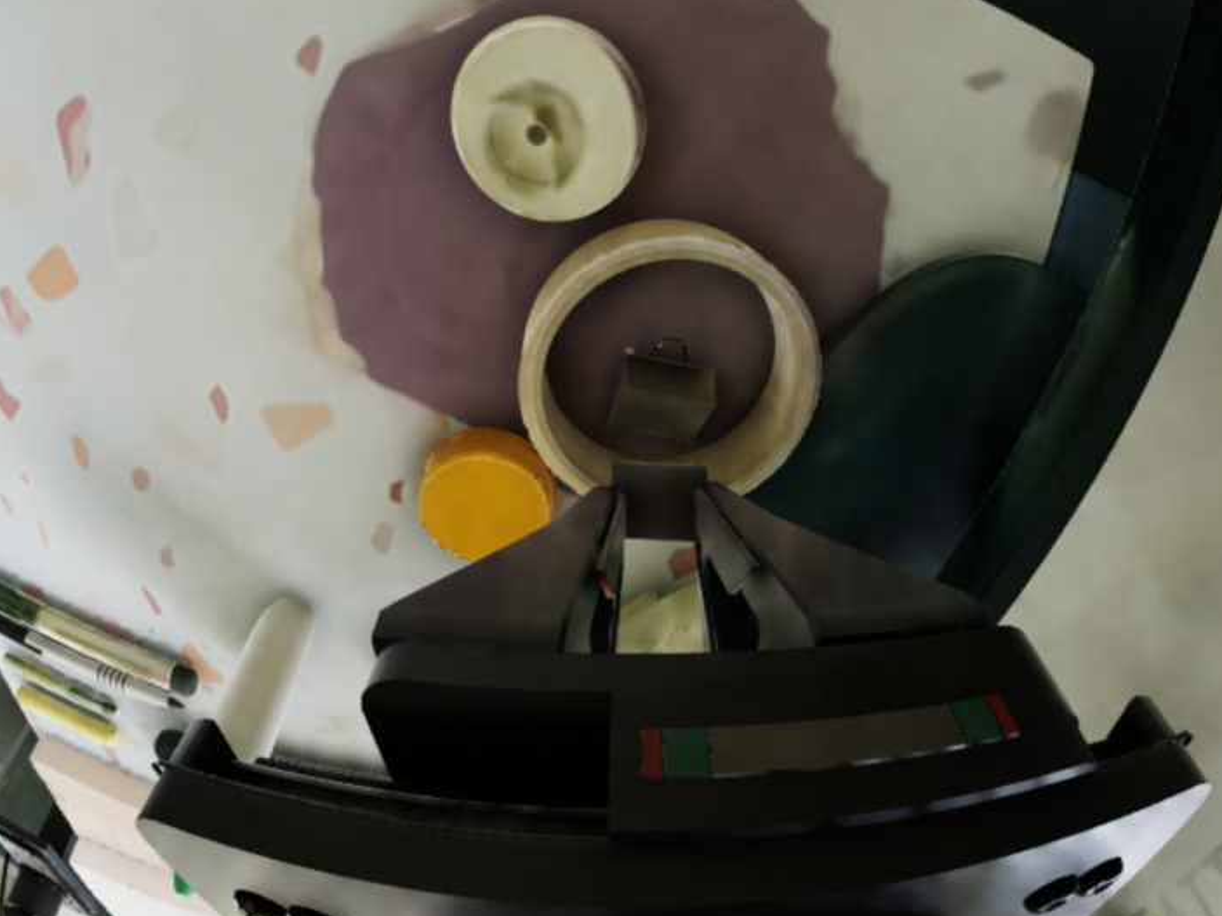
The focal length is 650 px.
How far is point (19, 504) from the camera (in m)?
0.202
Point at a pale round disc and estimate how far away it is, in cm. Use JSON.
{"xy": [544, 141], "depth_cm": 15.8}
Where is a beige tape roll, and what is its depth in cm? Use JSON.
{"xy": [739, 463], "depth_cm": 20.2}
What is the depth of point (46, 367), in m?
0.182
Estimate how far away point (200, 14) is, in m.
0.146
